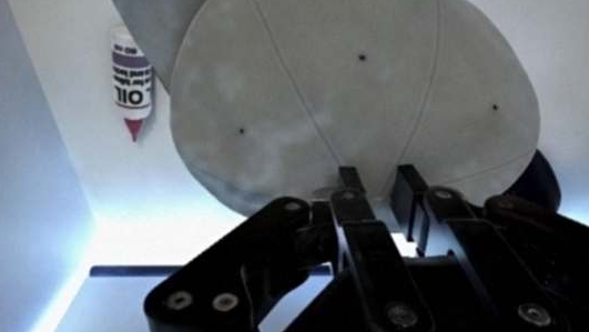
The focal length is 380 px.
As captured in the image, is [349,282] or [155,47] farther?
[155,47]

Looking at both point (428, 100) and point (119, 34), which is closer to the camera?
point (428, 100)

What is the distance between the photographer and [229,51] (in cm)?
16.9

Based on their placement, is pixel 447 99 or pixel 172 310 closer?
pixel 172 310

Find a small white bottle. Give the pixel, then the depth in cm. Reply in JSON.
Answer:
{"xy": [124, 47], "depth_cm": 42.8}

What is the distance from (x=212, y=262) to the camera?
93mm

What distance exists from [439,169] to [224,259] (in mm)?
105

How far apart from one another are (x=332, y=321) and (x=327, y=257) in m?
0.047

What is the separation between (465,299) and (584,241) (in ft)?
0.141

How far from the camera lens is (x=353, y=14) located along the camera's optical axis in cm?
15.2

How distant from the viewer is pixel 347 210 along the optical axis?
11.5cm

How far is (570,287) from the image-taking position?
109 mm

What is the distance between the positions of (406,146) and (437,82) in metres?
0.027

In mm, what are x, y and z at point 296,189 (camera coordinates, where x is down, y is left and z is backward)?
(10, -1, -161)

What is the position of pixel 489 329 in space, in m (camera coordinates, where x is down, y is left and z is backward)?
(0.033, -0.039, -0.075)

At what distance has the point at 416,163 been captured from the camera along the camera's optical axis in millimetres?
155

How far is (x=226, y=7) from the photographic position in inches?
6.74

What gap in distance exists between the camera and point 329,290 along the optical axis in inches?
3.42
